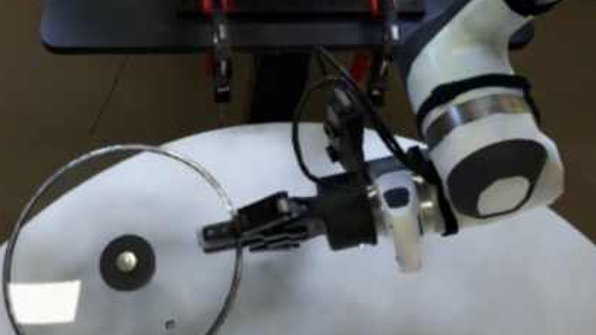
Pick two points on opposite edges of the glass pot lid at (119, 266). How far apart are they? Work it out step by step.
True size ≈ 24.9 cm
Endpoints: (2, 266), (242, 266)
Size in pixels = 242 - 2 = 240 px
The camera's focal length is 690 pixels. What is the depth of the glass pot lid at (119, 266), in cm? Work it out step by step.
Distance from the camera = focal length · true size / size in pixels = 690 · 24.9 / 240 = 71.6 cm
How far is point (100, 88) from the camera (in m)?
1.706
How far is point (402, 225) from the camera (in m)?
0.604
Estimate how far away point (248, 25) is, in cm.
82.0
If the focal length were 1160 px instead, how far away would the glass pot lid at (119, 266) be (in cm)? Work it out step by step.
Distance from the camera = focal length · true size / size in pixels = 1160 · 24.9 / 240 = 120.3 cm
